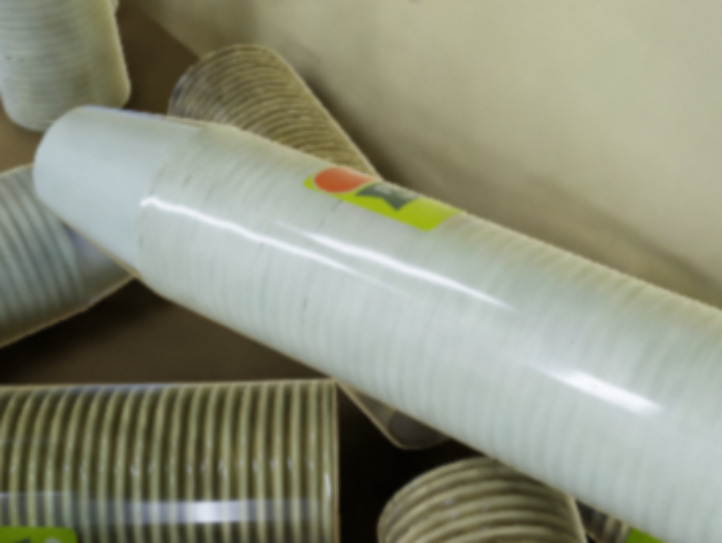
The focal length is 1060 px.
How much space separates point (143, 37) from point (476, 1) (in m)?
0.23

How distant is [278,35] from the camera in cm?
41.2

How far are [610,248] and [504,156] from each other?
0.151 feet

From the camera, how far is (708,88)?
9.80 inches

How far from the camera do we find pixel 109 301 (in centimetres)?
37.0

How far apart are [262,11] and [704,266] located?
214 millimetres

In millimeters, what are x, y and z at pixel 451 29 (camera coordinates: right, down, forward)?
(28, -73, 320)

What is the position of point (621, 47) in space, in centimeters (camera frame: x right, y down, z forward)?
(6.6, -5.7, 26.6)

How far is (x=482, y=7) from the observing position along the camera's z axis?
0.998ft

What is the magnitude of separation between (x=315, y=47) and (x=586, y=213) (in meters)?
0.14

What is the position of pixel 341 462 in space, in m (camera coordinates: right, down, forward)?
(-0.006, 0.057, 0.319)

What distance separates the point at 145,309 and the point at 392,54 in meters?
0.12

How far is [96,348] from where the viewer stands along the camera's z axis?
1.162 feet

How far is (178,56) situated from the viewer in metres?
0.48

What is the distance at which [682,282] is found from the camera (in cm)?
28.5

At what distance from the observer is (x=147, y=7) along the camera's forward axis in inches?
19.86

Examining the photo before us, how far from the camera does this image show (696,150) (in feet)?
0.85
